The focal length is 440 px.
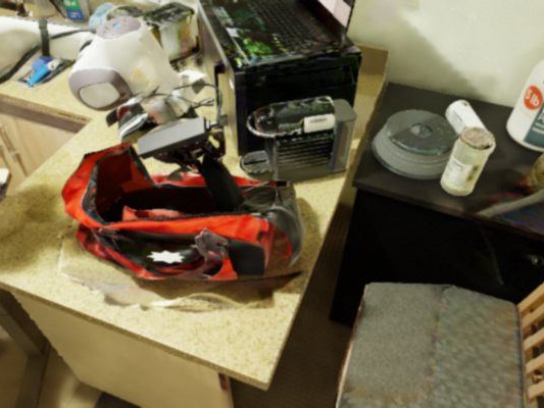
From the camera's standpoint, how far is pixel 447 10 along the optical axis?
4.761 feet

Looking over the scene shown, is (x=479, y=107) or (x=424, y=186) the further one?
(x=479, y=107)

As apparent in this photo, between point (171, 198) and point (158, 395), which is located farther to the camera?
point (158, 395)

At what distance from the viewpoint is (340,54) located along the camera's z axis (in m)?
1.170

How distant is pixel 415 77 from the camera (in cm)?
164.6

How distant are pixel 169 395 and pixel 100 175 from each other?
75.7 cm

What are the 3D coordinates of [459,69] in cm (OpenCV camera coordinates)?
(67.0, -47.9, 156.9)

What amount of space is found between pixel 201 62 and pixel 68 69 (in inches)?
19.49

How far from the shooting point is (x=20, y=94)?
1548 mm

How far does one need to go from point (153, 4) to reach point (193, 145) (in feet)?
4.018

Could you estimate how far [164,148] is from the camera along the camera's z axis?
2.580ft

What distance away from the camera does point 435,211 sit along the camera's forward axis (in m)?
1.278

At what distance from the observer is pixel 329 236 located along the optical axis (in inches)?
88.02

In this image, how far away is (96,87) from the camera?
0.745 metres

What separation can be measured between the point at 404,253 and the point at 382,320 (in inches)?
13.34

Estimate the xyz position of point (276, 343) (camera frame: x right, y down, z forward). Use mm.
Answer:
(9, 293, 928)

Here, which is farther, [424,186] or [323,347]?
[323,347]

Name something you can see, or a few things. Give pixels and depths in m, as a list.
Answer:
- round microwave cover (397,159): 1.307 m
- coffee maker (294,155): 1.174 m
- red duffel bag (200,249): 0.867 m
- wooden chair (412,343): 1.136 m
